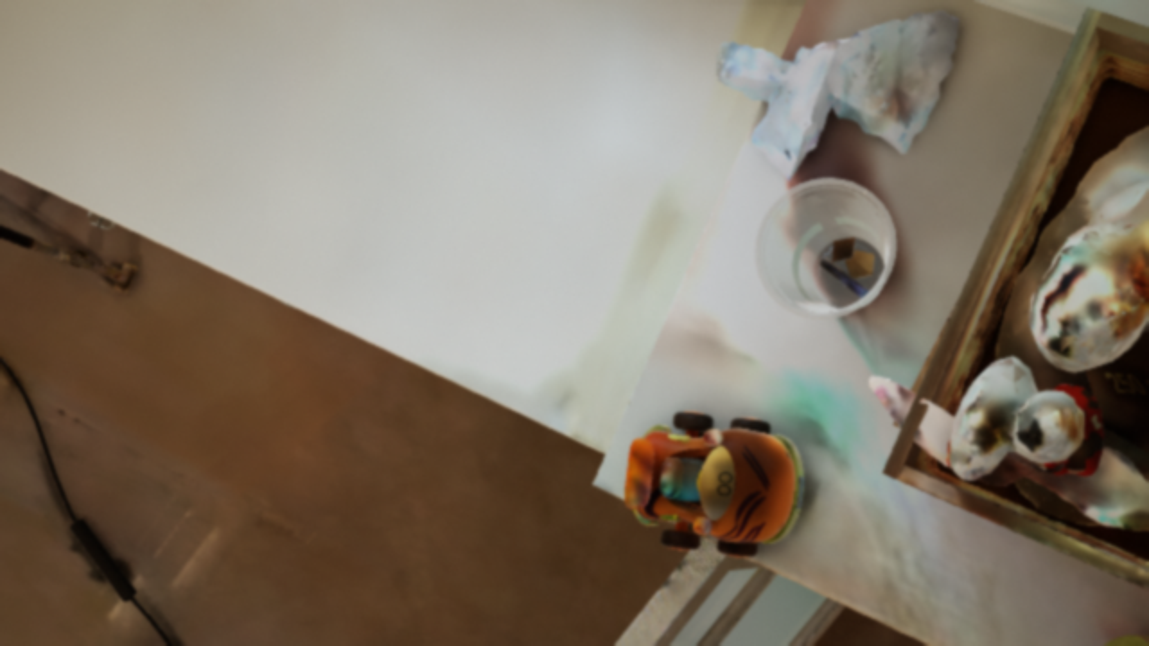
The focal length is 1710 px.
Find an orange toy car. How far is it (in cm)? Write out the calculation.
Location: (727, 472)
Endpoints: (626, 473), (802, 495)
Span in pixels = √((802 − 626)² + (495 − 473)²) = 177 px
True span ≈ 12.4 cm
Distance from the camera = focal length × true span / span in pixels = 1710 × 12.4 / 177 = 119.8 cm
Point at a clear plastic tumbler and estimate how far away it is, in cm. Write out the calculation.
Location: (789, 271)
Endpoints: (825, 178), (825, 318)
Span in pixels = 318 − 178 = 140 px
True span ≈ 9.3 cm
Distance from the camera = focal length × true span / span in pixels = 1710 × 9.3 / 140 = 113.6 cm
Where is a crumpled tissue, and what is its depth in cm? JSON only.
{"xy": [891, 106], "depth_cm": 121.4}
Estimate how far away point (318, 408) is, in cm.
255.1
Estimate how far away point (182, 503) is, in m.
2.612
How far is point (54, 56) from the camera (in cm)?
173.3
